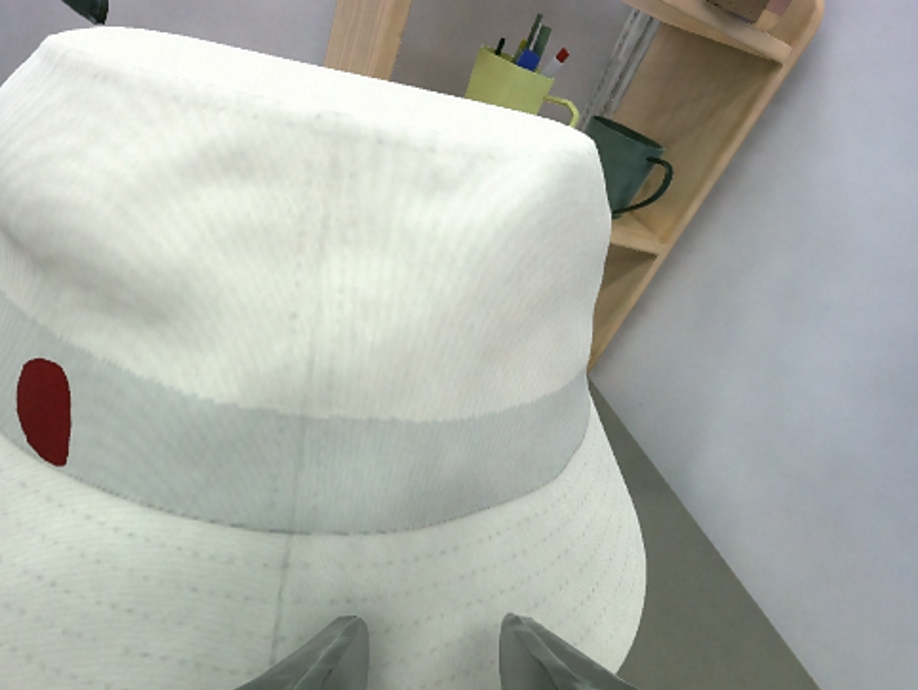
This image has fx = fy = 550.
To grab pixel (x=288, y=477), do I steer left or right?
Going by the photo, left.

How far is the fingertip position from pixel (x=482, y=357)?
I'd put it at 46 millimeters.

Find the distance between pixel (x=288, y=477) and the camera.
Roughly 98 millimeters from the viewpoint.

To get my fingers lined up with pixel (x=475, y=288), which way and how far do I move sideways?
Looks like 7 millimeters to the right.

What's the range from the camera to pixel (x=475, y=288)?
I'd estimate 99 millimeters.

